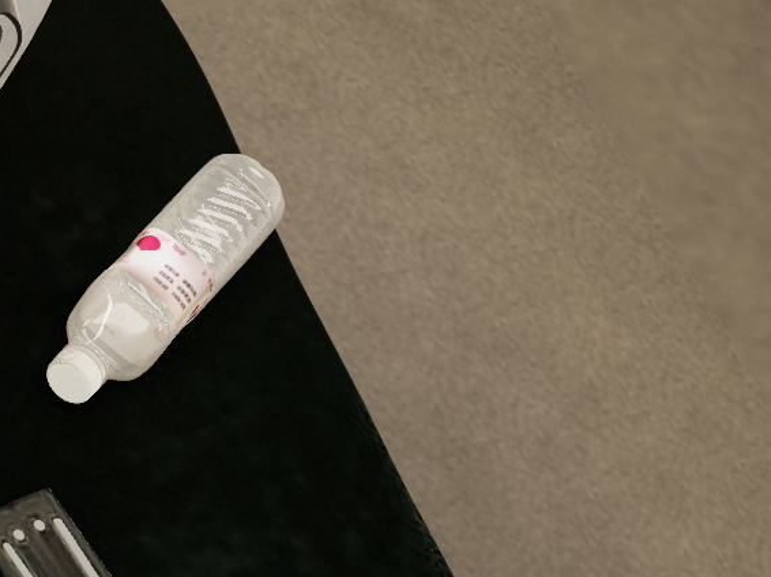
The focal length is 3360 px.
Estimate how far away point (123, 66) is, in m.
2.191
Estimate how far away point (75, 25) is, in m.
2.194
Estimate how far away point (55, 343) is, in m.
2.032
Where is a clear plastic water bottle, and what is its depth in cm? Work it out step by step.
Pixel: (214, 223)
Edges: (137, 236), (209, 301)
Size in the image = √((209 − 137)² + (301 − 236)²) = 97 px
Real size ≈ 5.9 cm
Depth = focal length × real size / size in the image = 3360 × 5.9 / 97 = 204.4 cm
